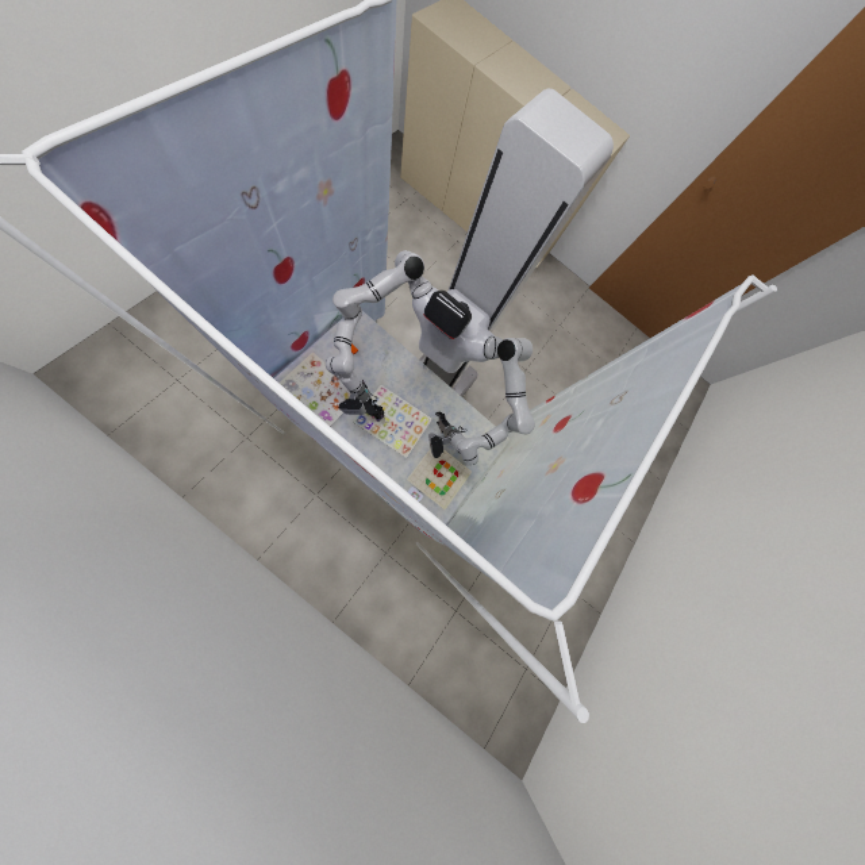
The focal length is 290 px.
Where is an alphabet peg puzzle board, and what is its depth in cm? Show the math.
Pixel: (368, 423)
Edges: (378, 440), (405, 400)
Span in pixels = √((405 - 378)² + (440 - 400)²) = 48 px
Real span ≈ 23.0 cm
Distance = focal length · real span / span in pixels = 290 · 23.0 / 48 = 139.0 cm
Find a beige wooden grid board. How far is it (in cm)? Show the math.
Pixel: (427, 468)
Edges: (420, 461), (457, 490)
Span in pixels = √((457 - 420)² + (490 - 461)²) = 47 px
Real span ≈ 22.2 cm
Distance = focal length · real span / span in pixels = 290 · 22.2 / 47 = 137.0 cm
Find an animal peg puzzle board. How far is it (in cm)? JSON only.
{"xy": [299, 398], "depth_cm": 131.0}
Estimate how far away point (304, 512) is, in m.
1.884
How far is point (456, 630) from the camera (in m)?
1.887
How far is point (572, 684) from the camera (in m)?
0.393
